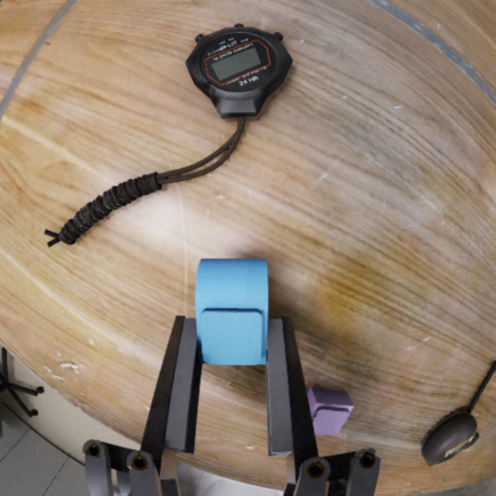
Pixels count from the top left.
Which way should the end effector shift to line up with the black braided strap at (148, 185), left or right? -> I'd say left.
lateral offset of the black stopwatch at (252, 55) from the gripper fingers? -> About 0.010 m right.
Give the along-axis distance from the fingertip plane to the black stopwatch at (252, 55). -> Roughly 0.101 m.
